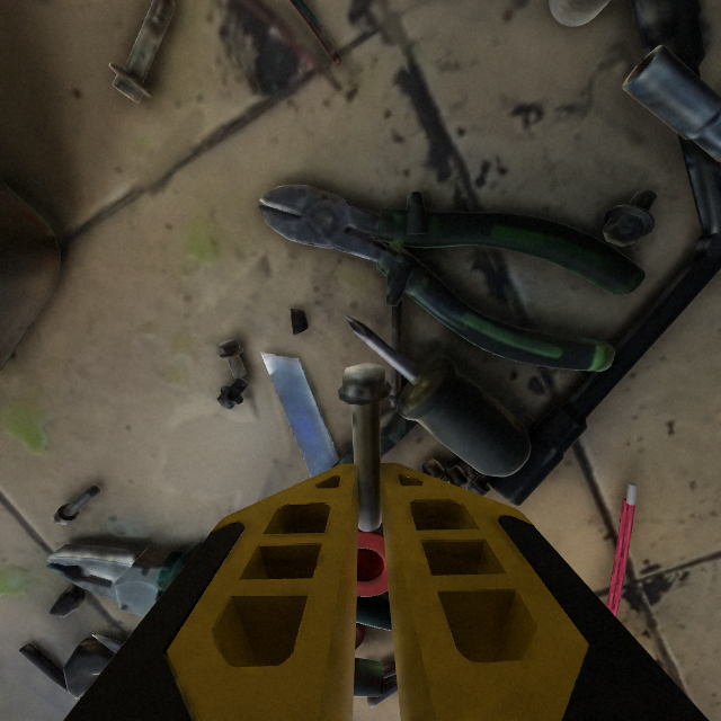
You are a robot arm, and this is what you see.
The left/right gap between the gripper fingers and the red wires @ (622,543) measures 0.128 m right.
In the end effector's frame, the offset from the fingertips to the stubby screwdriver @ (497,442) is 0.054 m right, 0.023 m down and 0.040 m forward.
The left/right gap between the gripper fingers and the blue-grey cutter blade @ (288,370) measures 0.037 m left.
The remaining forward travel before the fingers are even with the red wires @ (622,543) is 0.036 m.
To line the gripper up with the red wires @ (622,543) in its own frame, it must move 0.086 m down.
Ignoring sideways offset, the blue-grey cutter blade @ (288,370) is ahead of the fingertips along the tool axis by 0.074 m.
